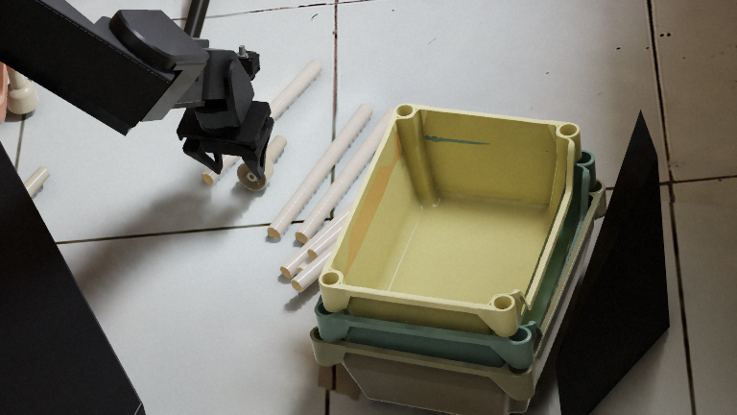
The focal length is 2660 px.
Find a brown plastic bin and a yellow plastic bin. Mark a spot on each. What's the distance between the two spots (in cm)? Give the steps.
Brown plastic bin: pixel (428, 378), depth ≈ 292.5 cm
Yellow plastic bin: pixel (496, 242), depth ≈ 306.4 cm
Difference across the image ≈ 16.9 cm
Depth difference = 306.4 - 292.5 = 13.9 cm
Total distance = sqrt(difference across the image^2 + depth difference^2) = sqrt(16.9^2 + 13.9^2) = 21.9 cm
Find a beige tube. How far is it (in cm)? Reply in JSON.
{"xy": [371, 137], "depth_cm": 331.4}
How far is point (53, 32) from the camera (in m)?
2.728
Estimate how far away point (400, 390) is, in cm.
296.8
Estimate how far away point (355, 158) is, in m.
3.290
